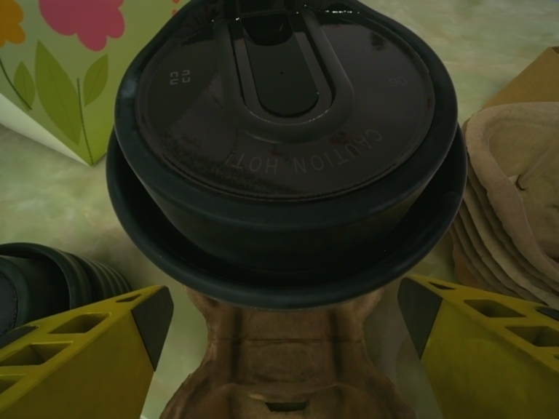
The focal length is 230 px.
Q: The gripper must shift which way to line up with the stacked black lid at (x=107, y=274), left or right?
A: left
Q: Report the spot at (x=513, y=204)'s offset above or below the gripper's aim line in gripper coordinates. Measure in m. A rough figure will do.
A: 0.03 meters up
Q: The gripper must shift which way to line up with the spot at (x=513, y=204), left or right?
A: right
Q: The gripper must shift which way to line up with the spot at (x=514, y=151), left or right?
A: right
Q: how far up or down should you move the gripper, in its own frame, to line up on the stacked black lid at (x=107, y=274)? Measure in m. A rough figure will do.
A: 0.03 meters down
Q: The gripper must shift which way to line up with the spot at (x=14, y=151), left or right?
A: left
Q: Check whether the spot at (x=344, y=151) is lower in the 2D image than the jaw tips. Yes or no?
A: no
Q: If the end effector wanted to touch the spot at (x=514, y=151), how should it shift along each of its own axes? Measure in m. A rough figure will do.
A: 0.13 meters right, 0.04 meters up, 0.06 meters forward
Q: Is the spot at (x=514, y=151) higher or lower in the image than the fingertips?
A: higher
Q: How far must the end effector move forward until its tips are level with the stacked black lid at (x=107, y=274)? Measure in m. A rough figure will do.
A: 0.04 meters
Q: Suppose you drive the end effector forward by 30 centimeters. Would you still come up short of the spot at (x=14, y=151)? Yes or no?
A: no
